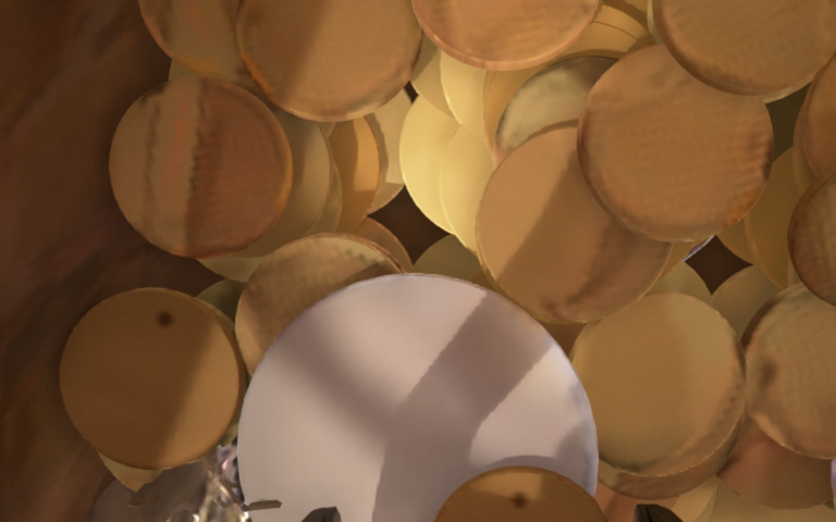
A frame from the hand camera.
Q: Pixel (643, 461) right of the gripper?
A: yes
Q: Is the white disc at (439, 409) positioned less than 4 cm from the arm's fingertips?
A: yes
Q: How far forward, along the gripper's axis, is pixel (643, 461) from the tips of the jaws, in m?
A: Roughly 0.016 m ahead of the tips.
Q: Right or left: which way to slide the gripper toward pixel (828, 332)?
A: Hmm, right.
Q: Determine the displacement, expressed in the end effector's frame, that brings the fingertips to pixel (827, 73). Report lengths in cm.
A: It's 4.5 cm to the right, 5.4 cm up and 3.3 cm forward in the gripper's frame.
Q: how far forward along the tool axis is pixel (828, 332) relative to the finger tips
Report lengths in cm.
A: Still 2.8 cm.
